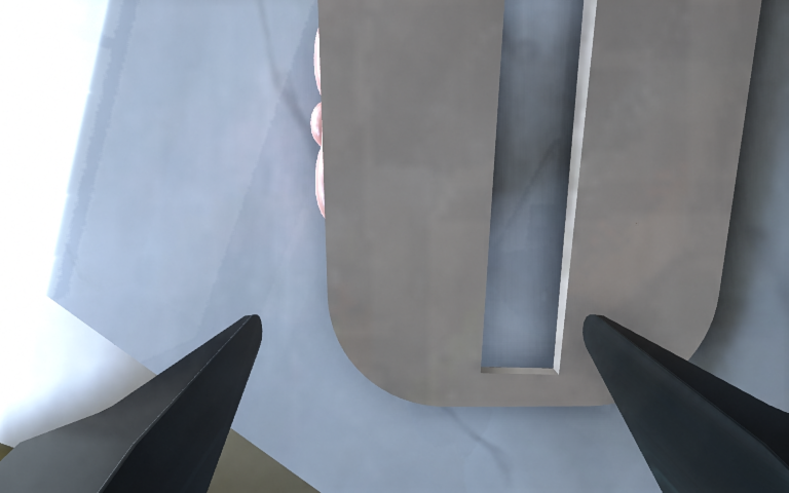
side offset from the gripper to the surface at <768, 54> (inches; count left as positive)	-3.8
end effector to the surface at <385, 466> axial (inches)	1.4
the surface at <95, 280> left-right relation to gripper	left
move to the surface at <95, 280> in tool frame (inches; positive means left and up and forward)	(6.1, -1.8, 3.8)
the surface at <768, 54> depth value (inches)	3.9
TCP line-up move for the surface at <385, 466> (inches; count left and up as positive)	(0.4, -3.9)
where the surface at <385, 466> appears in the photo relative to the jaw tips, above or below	below
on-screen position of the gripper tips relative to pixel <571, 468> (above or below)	above
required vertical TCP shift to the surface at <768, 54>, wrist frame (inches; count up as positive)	2.0
